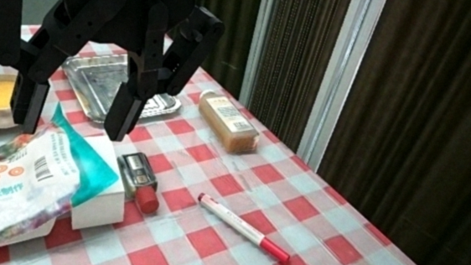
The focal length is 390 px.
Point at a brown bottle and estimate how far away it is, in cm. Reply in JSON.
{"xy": [241, 131], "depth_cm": 65.1}
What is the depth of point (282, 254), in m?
0.475
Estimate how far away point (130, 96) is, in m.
0.253
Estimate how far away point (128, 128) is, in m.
0.268
